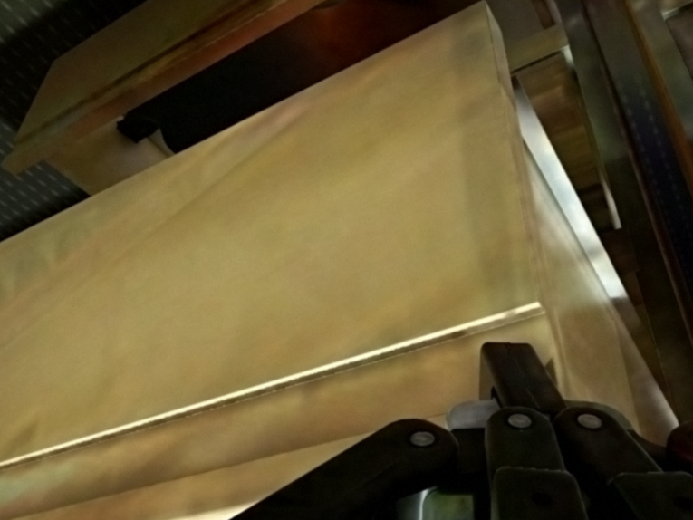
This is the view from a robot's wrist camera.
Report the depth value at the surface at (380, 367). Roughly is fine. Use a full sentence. In camera coordinates, the surface at (380, 367) has a depth of 21 cm.
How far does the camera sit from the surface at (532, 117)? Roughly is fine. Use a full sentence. From the lens, the surface at (532, 117) is about 30 cm away.
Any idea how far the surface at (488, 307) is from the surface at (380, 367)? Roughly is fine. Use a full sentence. The Euclidean distance from the surface at (488, 307) to the surface at (380, 367) measures 4 cm.
